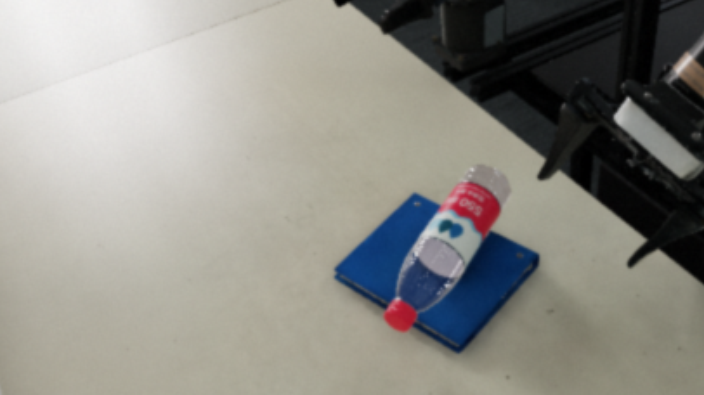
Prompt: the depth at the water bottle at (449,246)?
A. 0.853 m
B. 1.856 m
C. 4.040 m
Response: A. 0.853 m

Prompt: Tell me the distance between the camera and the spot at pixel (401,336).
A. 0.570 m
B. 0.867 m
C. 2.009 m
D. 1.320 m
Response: B. 0.867 m

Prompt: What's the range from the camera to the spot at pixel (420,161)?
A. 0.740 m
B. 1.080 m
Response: B. 1.080 m

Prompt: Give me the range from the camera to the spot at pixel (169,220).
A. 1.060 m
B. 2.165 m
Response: A. 1.060 m

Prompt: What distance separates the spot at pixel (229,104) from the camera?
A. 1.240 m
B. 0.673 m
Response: A. 1.240 m

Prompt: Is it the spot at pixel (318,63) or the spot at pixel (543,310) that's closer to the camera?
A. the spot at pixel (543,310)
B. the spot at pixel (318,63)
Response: A. the spot at pixel (543,310)

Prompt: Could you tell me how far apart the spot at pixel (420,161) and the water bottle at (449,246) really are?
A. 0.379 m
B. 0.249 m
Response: B. 0.249 m

